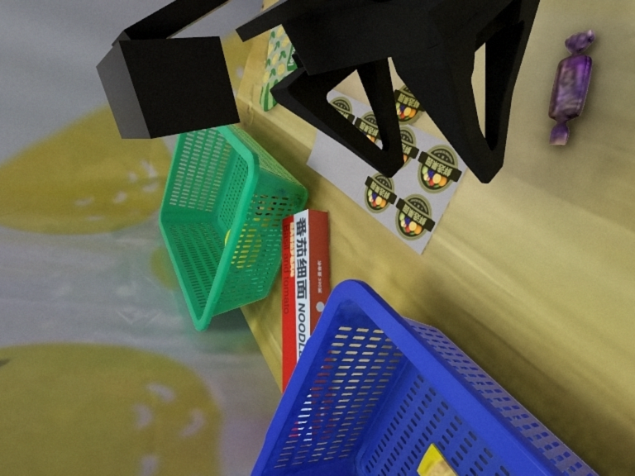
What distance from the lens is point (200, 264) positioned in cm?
66.7

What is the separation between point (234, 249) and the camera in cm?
48.2

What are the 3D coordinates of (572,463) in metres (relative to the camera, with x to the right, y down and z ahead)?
(0.157, 0.139, 0.221)

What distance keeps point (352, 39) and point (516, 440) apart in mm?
193

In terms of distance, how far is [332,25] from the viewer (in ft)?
0.432

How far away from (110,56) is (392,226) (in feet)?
1.076

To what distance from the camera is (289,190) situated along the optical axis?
51.1cm

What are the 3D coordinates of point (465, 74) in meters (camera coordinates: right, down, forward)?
(0.047, -0.052, 0.118)

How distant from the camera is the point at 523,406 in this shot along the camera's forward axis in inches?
10.74

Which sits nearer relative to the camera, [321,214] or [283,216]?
[321,214]

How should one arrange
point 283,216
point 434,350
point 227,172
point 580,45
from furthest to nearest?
point 227,172 → point 283,216 → point 580,45 → point 434,350

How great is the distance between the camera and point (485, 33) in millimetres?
129

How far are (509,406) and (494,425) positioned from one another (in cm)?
8.4

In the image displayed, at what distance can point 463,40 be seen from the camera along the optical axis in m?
0.108

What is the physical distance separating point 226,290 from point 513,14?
1.569 feet

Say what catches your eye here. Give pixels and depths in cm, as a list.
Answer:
- blue plastic basket [411, 414]: 35.3 cm
- green plastic basket [234, 205]: 75.0 cm
- purple wrapped candy [565, 104]: 25.8 cm

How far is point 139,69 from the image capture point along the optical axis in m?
0.094

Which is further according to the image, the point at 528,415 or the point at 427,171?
the point at 427,171
